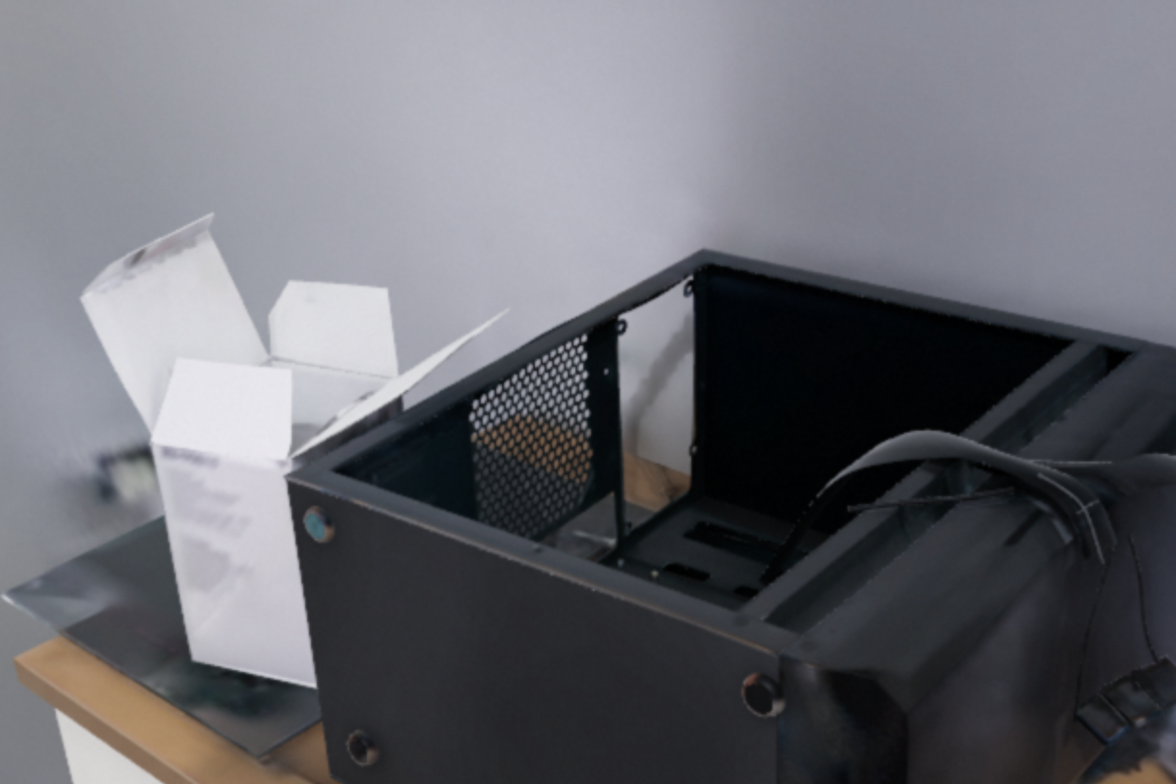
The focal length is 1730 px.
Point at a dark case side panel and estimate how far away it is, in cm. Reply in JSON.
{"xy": [126, 611], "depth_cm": 106.7}
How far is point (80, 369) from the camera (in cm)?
174.7
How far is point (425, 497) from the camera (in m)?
0.890
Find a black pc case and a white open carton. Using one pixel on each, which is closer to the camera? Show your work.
Black pc case: at (866, 607), depth: about 67.6 cm
White open carton: at (207, 437), depth: about 92.7 cm
Depths: 67.6 < 92.7
Answer: black pc case
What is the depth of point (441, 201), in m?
1.253
